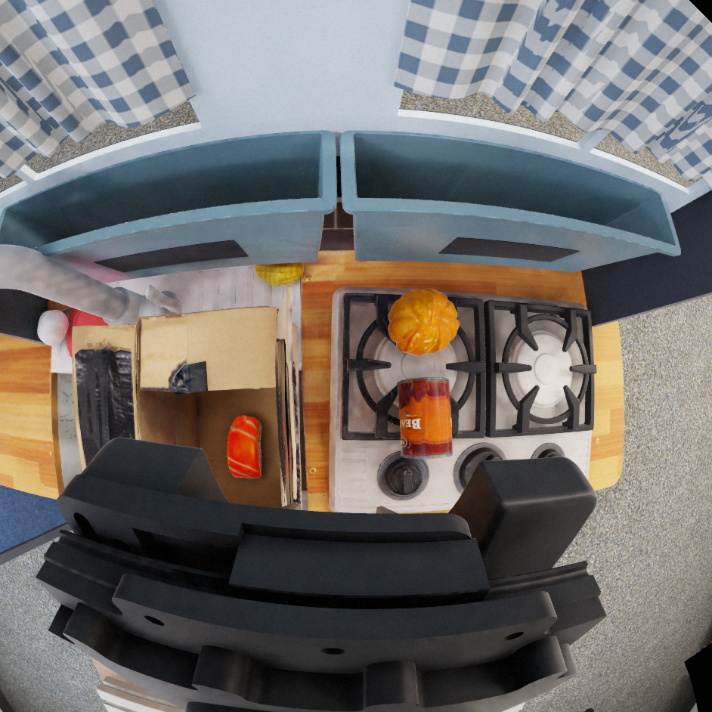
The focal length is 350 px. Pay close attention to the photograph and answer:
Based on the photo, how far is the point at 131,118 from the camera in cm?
11.4

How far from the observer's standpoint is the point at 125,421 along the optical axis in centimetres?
20.8

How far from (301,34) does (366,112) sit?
61 mm

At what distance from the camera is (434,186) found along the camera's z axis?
225 millimetres

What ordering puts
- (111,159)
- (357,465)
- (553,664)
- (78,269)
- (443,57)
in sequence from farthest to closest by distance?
(357,465) > (78,269) > (111,159) > (443,57) > (553,664)

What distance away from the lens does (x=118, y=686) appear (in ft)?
0.850

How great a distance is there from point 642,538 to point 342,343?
1434mm

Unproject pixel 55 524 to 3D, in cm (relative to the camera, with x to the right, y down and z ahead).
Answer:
(-80.2, 44.5, 59.9)

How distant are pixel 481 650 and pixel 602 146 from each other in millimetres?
1734

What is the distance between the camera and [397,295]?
324 mm

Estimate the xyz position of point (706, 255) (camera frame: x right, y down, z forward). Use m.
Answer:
(0.295, -0.087, 0.176)

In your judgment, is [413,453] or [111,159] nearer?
[111,159]

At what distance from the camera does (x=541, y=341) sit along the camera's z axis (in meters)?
0.332

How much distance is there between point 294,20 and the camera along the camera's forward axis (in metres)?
0.091

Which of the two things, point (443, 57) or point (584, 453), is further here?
point (584, 453)

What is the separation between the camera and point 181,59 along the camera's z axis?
10.0 centimetres

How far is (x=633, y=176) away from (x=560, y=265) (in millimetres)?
121
